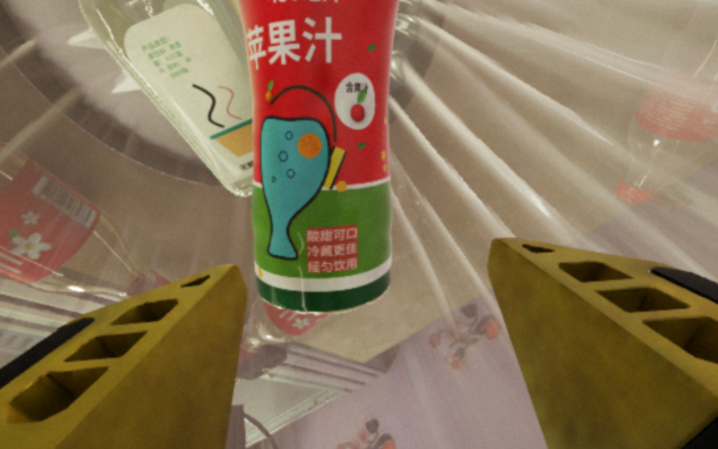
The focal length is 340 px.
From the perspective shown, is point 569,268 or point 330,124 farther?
point 330,124

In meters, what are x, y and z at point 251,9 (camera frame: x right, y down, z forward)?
(-0.036, -0.072, 0.110)

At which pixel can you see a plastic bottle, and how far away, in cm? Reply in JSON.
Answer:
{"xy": [331, 148], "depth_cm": 11.6}

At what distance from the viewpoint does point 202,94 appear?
0.143 m

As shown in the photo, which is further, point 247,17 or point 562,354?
point 247,17

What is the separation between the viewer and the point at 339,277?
0.417 feet

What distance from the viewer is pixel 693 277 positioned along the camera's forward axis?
65mm

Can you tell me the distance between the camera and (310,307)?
0.129 metres

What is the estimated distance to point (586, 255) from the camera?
80mm

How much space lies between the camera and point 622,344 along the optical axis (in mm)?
54

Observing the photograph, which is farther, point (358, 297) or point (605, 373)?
point (358, 297)

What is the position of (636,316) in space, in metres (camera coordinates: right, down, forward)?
(0.045, 0.015, 0.056)

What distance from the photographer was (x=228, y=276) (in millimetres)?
93

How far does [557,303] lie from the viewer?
0.070 m

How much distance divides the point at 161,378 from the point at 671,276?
0.320 feet

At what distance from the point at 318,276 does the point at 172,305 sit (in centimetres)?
5.5

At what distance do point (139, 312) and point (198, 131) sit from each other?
0.102 m

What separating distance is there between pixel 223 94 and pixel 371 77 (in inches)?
2.74
